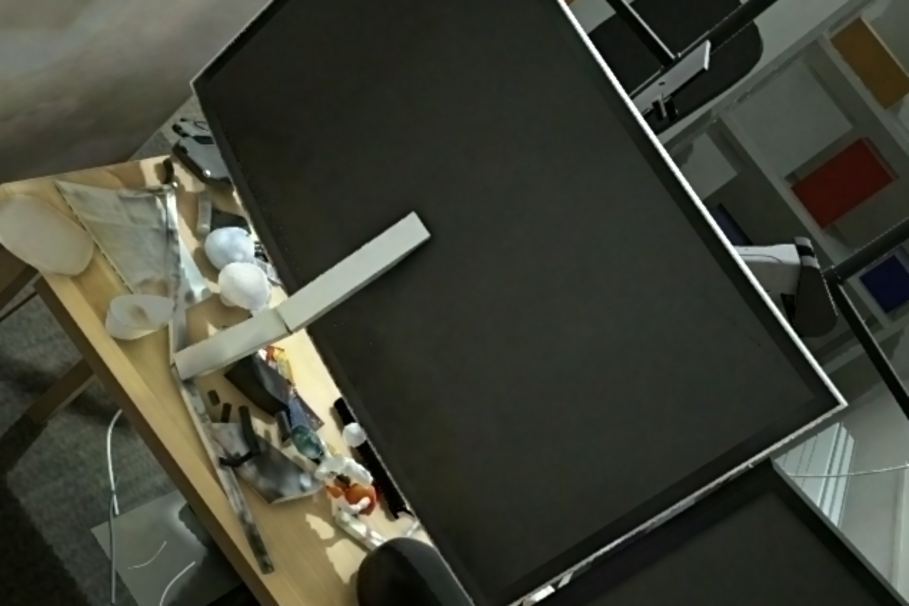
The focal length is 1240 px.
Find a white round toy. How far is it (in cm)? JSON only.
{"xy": [256, 289], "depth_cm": 138.7}
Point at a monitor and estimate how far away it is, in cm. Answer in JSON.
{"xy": [520, 165], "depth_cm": 116.8}
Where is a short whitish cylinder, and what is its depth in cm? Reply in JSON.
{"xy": [133, 322], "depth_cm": 121.1}
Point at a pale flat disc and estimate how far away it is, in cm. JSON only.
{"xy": [25, 226], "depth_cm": 122.9}
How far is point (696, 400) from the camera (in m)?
1.118
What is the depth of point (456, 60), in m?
1.211
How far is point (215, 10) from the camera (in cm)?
157.2
